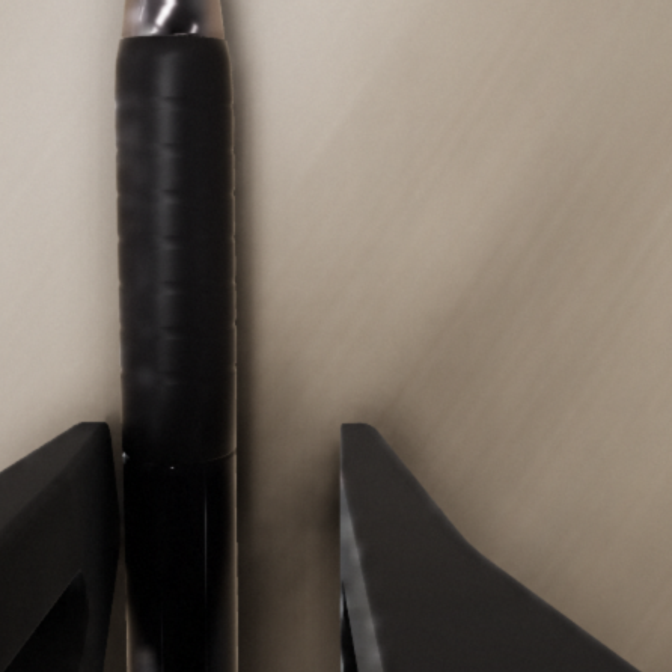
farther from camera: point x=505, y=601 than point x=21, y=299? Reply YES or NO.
NO.
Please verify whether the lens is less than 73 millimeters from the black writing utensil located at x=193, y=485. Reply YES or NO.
NO.
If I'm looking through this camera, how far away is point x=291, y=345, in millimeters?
113 millimeters.
